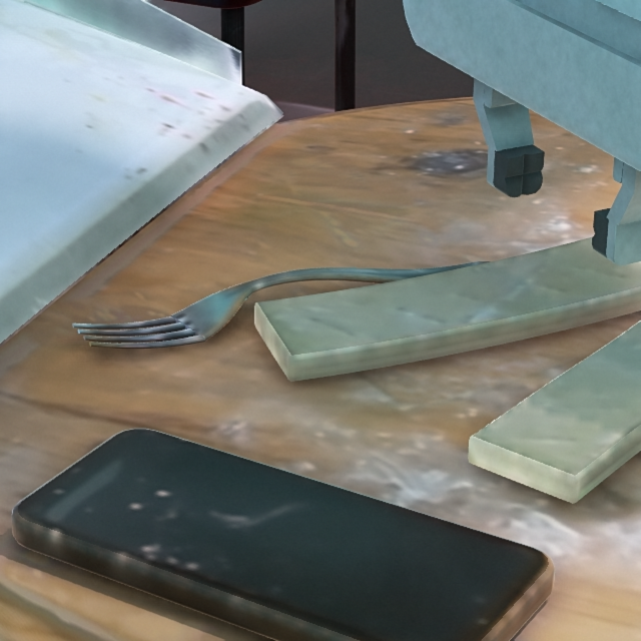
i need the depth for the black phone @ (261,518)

66.1 centimetres

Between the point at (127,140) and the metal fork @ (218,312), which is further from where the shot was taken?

the point at (127,140)

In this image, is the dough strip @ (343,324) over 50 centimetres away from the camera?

yes

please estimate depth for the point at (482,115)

84.6 centimetres

